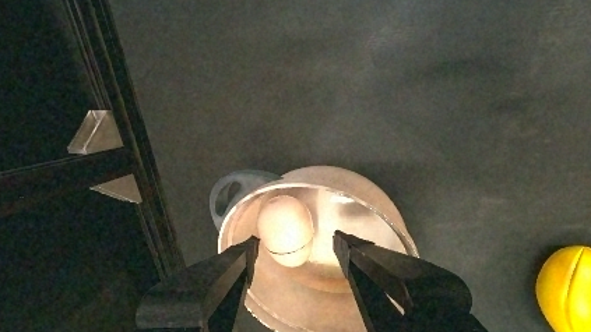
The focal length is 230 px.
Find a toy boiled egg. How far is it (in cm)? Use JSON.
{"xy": [287, 212], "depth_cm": 14.2}
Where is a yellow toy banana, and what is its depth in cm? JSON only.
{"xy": [580, 271], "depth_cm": 11.4}
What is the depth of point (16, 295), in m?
0.148
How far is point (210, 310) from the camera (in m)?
0.073
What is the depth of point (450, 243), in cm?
15.2
